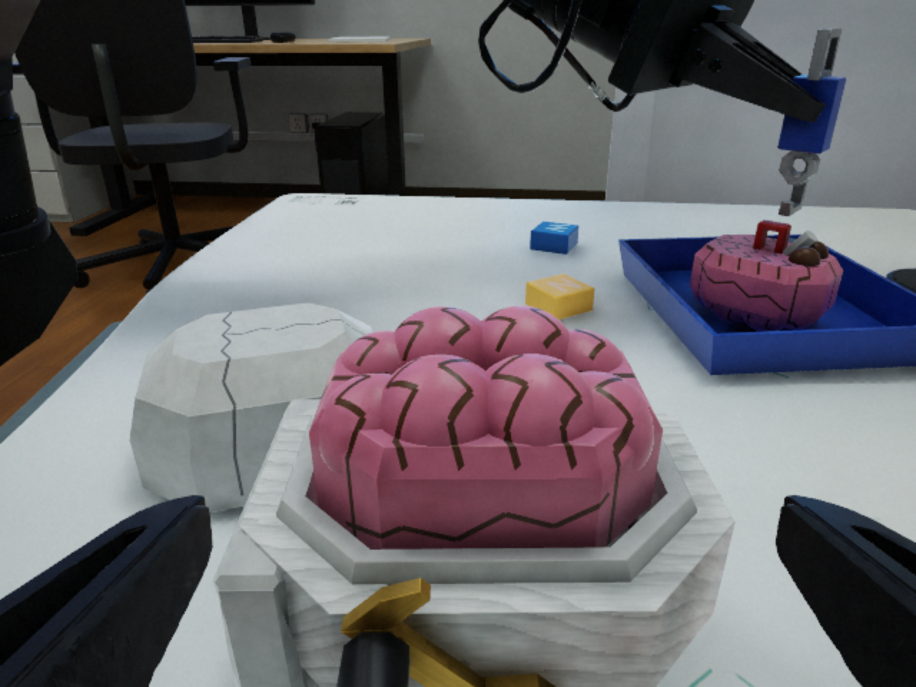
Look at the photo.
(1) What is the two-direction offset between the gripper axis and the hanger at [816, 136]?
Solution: 178 millimetres right, 63 millimetres up
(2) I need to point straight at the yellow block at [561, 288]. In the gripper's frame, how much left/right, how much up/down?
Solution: 56 millimetres right, 22 millimetres down
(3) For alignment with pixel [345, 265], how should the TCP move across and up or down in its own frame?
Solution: 86 millimetres left, 23 millimetres down
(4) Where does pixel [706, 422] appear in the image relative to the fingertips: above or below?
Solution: Above
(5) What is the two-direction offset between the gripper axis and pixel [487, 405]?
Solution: 0 millimetres left, 10 millimetres up
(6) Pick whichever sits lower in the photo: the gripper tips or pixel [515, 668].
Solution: Pixel [515, 668]
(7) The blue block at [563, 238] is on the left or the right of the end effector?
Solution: Right
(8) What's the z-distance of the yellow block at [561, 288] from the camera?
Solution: 383 millimetres
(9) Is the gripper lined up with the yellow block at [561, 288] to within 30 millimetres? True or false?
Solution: False
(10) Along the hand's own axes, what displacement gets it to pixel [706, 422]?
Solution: 102 millimetres right, 58 millimetres down, 175 millimetres forward
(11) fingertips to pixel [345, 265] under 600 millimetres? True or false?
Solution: True
